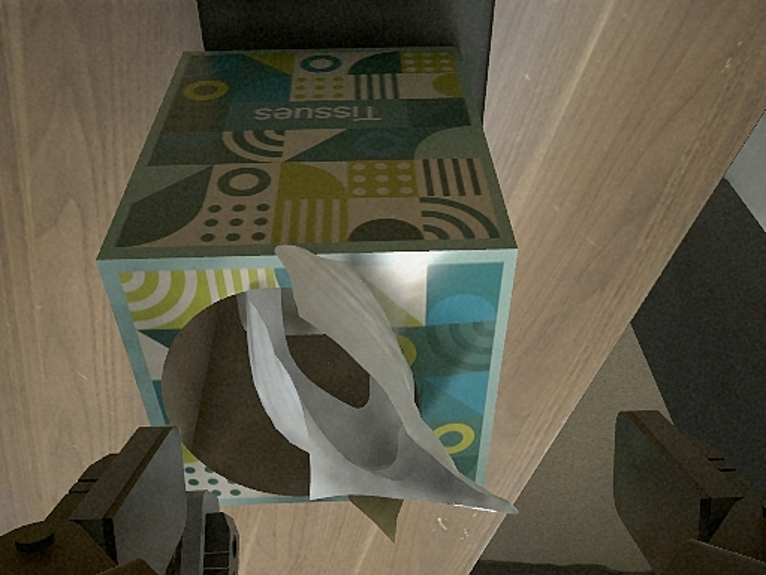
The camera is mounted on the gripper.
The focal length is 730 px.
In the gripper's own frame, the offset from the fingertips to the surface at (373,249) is 0.5 cm to the left, 3.4 cm up and 4.7 cm forward.
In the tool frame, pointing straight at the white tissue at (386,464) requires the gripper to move down.
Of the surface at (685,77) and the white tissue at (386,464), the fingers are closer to the white tissue at (386,464).
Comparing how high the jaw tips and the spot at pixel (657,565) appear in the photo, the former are higher.
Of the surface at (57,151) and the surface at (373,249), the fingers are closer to the surface at (373,249).
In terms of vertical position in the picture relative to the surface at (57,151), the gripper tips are further down.
